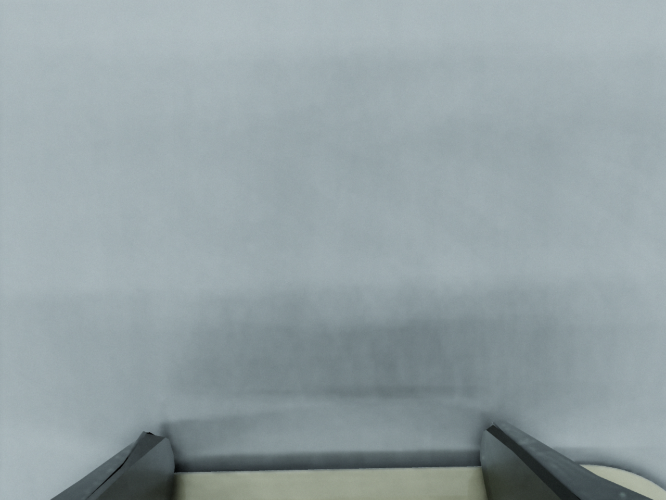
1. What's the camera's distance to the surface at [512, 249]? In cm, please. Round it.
13cm
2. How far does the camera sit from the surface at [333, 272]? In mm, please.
133mm
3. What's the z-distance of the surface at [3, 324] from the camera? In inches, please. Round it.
5in
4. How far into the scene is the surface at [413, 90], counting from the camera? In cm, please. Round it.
12cm
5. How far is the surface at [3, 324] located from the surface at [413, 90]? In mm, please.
95mm
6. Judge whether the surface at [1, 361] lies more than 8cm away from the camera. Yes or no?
yes
